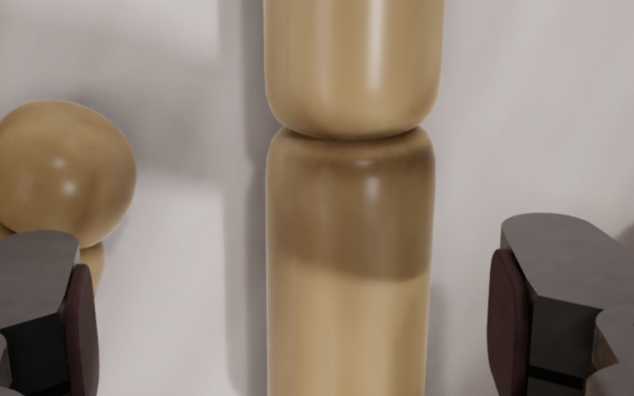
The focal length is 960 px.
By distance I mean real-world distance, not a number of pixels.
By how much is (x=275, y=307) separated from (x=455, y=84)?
0.085 m

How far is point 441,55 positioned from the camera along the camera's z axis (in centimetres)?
25.4

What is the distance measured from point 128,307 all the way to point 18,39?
0.306ft

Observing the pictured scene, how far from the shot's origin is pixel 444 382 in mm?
320

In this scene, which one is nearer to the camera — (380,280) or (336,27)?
(336,27)

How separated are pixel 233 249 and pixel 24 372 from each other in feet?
0.436

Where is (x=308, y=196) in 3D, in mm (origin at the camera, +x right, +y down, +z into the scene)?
(-2, 0, 252)

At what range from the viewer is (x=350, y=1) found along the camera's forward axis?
0.764 feet

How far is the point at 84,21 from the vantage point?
0.932 feet

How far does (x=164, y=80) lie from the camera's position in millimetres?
289

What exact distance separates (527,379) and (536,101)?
0.118m

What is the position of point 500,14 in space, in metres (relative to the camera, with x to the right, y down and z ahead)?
(0.053, -0.052, 0.281)

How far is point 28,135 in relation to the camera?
254mm

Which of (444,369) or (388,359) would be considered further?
(444,369)

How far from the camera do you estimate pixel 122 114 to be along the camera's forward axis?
293 millimetres

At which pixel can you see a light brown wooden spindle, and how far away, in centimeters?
(325, 290), 25.9 centimeters

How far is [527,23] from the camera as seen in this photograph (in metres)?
0.282

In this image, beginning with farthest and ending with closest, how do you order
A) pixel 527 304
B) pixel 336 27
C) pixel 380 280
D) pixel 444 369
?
pixel 444 369, pixel 380 280, pixel 336 27, pixel 527 304
